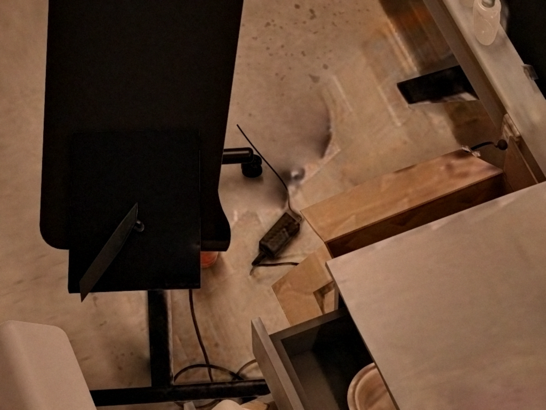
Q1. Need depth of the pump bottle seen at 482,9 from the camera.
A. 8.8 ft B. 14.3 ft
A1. B

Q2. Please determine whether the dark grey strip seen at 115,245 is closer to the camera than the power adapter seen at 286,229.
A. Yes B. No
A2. A

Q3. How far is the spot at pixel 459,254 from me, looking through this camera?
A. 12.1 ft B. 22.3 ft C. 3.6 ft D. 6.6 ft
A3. A

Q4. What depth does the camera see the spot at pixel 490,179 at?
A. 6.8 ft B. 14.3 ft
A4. B

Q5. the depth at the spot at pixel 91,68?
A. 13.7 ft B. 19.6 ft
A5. A

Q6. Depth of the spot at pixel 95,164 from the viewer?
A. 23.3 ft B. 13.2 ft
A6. B

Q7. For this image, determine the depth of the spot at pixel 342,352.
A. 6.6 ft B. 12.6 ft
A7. B

